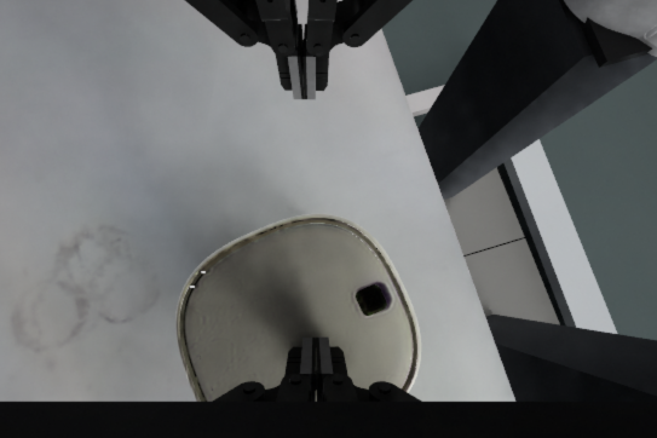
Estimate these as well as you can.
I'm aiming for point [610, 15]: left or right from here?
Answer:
right
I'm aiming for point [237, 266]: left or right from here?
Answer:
left
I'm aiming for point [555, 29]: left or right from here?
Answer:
right
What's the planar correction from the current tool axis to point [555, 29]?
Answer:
26.1 cm right, then 24.1 cm up
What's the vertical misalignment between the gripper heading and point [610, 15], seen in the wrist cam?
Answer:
24.0 cm up
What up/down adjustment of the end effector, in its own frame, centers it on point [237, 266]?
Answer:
4.1 cm up
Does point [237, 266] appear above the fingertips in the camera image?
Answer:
yes
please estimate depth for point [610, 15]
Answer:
approx. 35.5 cm
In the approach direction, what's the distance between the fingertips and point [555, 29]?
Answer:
approx. 25.3 cm
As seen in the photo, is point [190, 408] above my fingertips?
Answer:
no
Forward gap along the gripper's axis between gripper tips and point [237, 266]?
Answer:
approx. 3.0 cm
